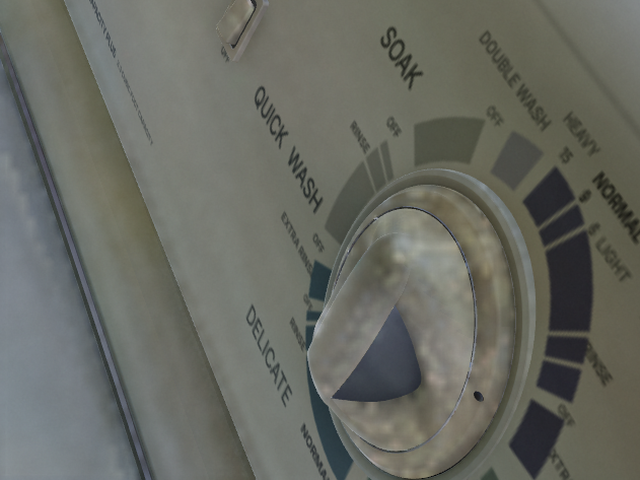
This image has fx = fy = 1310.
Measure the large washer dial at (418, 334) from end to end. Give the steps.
Actual size ≈ 6.3 cm
Opposite edges: (369, 460), (471, 201)
Apparent size = √((471 - 369)² + (460 - 201)²) = 278 px
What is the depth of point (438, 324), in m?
0.264
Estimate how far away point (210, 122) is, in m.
0.377
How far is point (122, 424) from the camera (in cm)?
39.4
